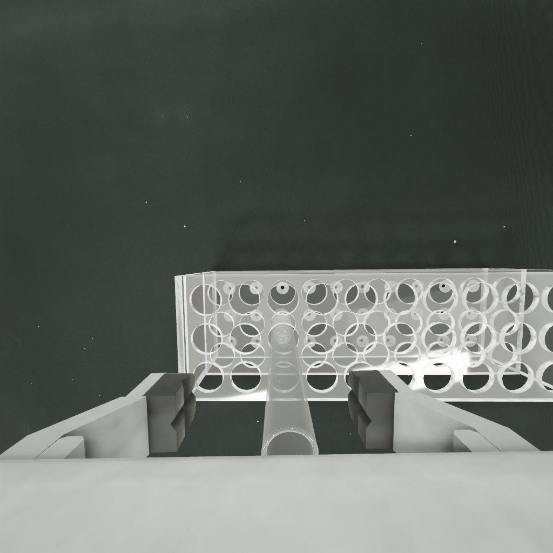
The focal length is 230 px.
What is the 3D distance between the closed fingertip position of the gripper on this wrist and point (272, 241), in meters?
0.145

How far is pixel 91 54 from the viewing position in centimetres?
20.5

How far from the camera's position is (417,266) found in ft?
0.695

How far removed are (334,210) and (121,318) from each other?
8.76 inches

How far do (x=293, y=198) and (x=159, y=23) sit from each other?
0.624 feet

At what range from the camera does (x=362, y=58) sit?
20.1 cm

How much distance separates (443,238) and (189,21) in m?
0.292

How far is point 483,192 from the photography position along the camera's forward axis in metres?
0.207

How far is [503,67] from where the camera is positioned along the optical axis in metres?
0.200

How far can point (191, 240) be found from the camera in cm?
21.4

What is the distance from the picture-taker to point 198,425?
0.741 ft

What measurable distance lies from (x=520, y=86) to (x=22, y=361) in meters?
0.517

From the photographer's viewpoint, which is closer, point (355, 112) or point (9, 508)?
point (9, 508)

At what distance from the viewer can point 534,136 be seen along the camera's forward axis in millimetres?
203

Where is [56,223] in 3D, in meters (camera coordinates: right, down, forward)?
(-0.203, -0.049, 0.216)

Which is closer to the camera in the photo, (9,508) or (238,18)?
(9,508)

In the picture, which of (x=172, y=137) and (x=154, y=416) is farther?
(x=172, y=137)

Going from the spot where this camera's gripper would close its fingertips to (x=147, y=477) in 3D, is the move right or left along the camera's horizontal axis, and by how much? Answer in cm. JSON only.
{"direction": "left", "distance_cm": 1.7}

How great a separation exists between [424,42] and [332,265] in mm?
205

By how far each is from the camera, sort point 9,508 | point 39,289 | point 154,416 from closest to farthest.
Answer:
point 9,508 < point 154,416 < point 39,289

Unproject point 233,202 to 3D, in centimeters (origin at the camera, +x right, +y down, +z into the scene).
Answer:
(-3.9, -6.7, 21.1)

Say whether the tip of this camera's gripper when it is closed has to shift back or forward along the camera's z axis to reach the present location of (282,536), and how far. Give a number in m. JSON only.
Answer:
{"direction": "back", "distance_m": 0.063}

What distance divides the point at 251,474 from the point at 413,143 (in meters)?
0.257

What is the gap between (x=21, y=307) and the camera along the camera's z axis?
221 mm

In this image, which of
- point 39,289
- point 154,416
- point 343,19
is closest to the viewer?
point 154,416

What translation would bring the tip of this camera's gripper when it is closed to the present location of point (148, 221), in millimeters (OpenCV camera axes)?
(-116, -93, 125)

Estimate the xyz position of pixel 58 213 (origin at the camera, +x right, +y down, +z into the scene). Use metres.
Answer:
(-0.201, -0.058, 0.215)
